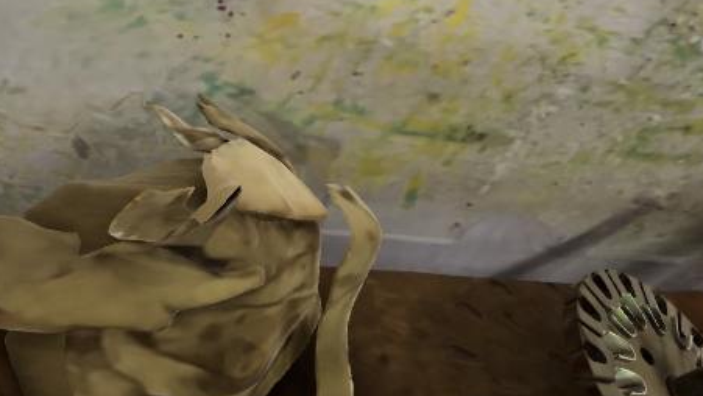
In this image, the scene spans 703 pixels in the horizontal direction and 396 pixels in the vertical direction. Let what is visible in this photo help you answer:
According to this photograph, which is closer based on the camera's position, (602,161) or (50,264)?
(50,264)

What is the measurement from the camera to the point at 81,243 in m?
0.33

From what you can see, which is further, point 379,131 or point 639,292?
point 379,131

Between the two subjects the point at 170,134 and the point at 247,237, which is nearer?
the point at 247,237

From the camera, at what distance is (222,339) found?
33.4cm

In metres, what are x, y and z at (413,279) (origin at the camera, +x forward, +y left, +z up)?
(0.479, -0.035, -0.048)

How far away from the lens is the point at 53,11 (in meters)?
0.41

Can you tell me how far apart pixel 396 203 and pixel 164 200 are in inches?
11.28

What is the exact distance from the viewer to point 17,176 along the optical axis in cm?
49.3

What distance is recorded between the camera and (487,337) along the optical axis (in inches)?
18.29

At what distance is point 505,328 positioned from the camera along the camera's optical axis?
472 mm

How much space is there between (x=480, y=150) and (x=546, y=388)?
0.15 metres

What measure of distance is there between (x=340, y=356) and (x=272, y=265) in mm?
81

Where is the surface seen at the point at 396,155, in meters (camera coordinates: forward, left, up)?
(0.519, -0.028, 0.029)

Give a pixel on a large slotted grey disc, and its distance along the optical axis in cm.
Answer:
(622, 384), 40.4 cm

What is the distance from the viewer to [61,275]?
1.101 ft

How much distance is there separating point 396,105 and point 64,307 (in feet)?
0.79

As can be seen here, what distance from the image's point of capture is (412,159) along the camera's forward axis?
1.718 ft
